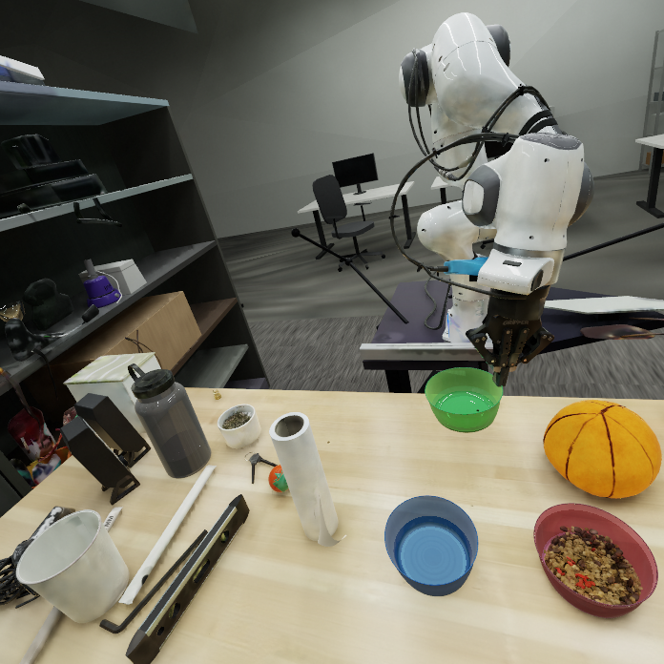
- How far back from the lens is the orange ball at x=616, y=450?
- approximately 48.4 centimetres
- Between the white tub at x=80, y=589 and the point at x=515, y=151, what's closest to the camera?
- the point at x=515, y=151
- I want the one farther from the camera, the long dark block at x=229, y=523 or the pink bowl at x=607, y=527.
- the long dark block
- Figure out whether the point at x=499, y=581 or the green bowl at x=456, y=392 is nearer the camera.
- the point at x=499, y=581
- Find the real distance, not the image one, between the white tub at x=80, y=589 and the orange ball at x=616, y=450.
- approximately 72.9 centimetres
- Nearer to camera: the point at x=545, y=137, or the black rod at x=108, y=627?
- the point at x=545, y=137
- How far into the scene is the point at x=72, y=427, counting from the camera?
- approximately 67.7 centimetres
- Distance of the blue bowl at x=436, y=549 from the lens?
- approximately 51.5 centimetres
